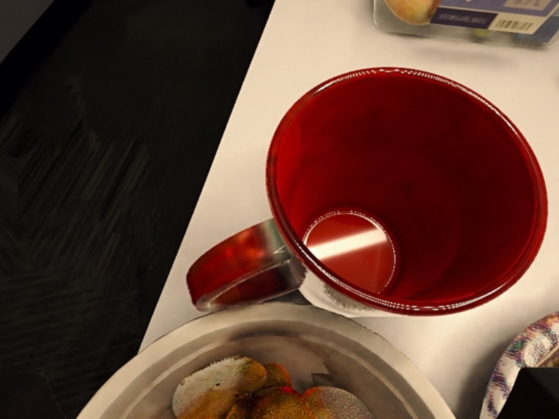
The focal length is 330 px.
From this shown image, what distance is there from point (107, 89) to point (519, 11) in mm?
1303

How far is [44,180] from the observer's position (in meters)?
1.097

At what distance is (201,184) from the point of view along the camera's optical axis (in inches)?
42.27

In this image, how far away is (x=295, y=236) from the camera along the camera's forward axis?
93mm

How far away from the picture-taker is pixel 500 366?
0.146 m

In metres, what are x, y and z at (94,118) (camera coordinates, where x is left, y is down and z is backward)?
(0.620, -0.307, -1.183)

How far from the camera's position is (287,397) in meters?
0.157

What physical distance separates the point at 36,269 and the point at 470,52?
3.750 feet

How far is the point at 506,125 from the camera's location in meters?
0.106

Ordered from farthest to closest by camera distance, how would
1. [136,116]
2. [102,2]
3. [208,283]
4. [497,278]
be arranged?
[102,2] → [136,116] → [208,283] → [497,278]

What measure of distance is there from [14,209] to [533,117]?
1.281 metres

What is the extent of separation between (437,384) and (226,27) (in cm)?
146.6

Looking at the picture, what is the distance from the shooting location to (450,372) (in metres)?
0.176

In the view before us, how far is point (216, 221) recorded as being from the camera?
214 mm

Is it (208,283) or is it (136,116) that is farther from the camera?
(136,116)

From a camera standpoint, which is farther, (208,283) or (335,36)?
(335,36)

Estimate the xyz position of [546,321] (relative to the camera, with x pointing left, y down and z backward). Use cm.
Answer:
(-13.0, 5.4, -15.2)

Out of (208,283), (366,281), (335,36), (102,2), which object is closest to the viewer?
(208,283)

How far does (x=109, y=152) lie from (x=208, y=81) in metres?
0.422

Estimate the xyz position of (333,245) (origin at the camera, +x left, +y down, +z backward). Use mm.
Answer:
(-33, 22, -199)

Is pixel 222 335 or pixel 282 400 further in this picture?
pixel 282 400

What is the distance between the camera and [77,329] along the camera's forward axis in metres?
0.923

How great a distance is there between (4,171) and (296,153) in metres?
1.312
